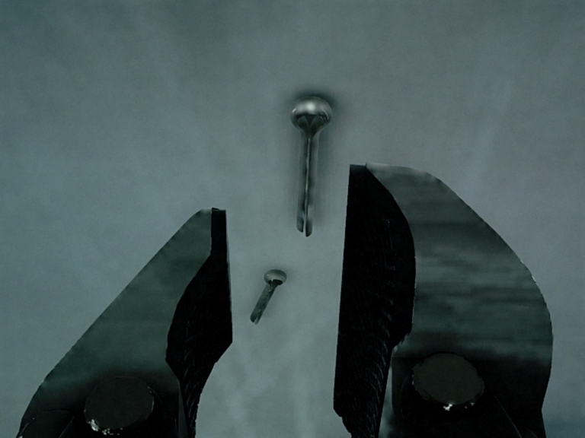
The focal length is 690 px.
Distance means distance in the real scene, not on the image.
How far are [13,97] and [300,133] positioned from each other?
2.28 inches

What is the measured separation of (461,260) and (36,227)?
0.445ft

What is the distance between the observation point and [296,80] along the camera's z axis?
133 millimetres

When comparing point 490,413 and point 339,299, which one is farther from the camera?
point 339,299

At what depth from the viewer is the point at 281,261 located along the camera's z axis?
204 mm

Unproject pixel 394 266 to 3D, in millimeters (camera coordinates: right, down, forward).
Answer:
(13, 6, 85)

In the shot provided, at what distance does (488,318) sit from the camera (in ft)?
0.274

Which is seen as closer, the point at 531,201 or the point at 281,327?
the point at 531,201

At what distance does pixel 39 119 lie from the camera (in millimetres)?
144

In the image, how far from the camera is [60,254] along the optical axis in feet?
0.660

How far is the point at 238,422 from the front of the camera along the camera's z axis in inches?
15.47

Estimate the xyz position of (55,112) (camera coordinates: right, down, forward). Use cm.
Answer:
(-4.9, -2.2, 14.2)

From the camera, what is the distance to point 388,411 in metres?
0.085

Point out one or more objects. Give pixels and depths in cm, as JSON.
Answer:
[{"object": "silver cotter pin", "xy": [297, 119], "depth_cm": 13.7}]

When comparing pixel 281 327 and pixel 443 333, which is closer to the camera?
pixel 443 333

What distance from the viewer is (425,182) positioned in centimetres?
9.5

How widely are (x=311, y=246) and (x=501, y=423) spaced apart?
12.5cm

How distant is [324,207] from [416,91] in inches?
1.91
